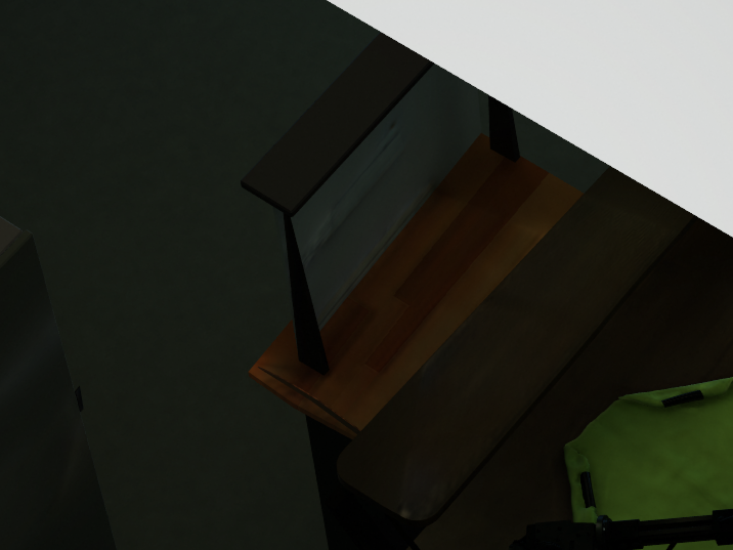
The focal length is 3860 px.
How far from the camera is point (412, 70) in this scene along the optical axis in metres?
4.487

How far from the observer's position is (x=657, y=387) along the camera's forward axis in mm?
4507

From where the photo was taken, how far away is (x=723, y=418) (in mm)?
4475

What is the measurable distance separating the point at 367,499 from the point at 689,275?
53.4cm

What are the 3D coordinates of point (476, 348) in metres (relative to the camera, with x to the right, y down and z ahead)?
(0.125, 0.084, 4.404)

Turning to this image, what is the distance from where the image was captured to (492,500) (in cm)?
444.1

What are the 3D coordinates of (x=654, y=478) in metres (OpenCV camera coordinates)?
(0.331, 0.234, 4.437)

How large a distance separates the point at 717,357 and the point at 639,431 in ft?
0.447

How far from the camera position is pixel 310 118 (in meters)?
4.460

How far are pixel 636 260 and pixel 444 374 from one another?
265 mm

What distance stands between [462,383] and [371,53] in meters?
0.414

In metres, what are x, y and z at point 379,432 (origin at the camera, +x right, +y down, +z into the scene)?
(0.014, 0.178, 4.353)

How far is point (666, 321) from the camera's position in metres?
4.557

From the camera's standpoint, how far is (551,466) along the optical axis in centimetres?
445.9

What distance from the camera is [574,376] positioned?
4.524 m

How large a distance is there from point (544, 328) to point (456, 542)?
264 mm

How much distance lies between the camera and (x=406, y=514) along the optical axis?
429.1 cm

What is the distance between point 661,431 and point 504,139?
52.4 centimetres
